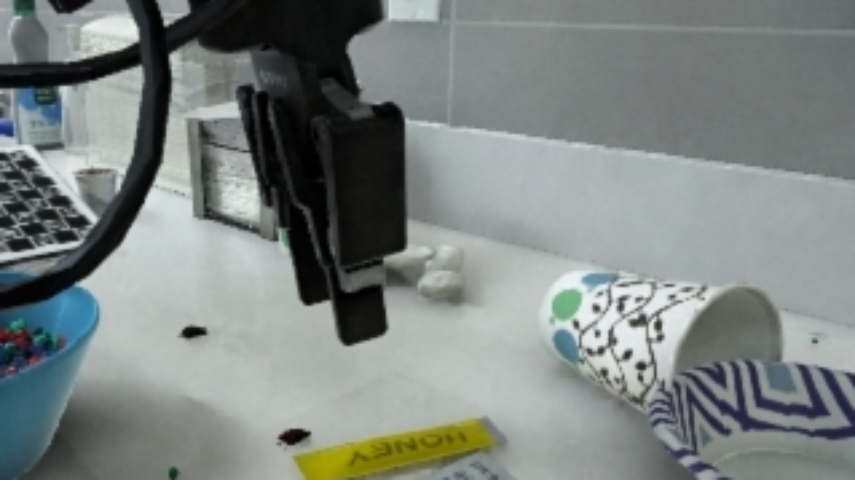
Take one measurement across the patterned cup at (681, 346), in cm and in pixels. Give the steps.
Actual size ≈ 13.3 cm
Edge pixels: (538, 336), (782, 353)
Size in the image = √((782 - 538)² + (353 - 336)²) = 245 px
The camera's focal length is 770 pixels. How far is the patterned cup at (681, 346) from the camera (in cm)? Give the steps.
Distance from the camera = focal length · actual size / size in the image = 770 · 13.3 / 245 = 41.8 cm
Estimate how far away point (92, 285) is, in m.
0.612
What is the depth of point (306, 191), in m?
0.297
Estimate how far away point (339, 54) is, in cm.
27.8
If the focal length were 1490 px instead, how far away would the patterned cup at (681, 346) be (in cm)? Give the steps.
Distance from the camera = focal length · actual size / size in the image = 1490 · 13.3 / 245 = 80.9 cm
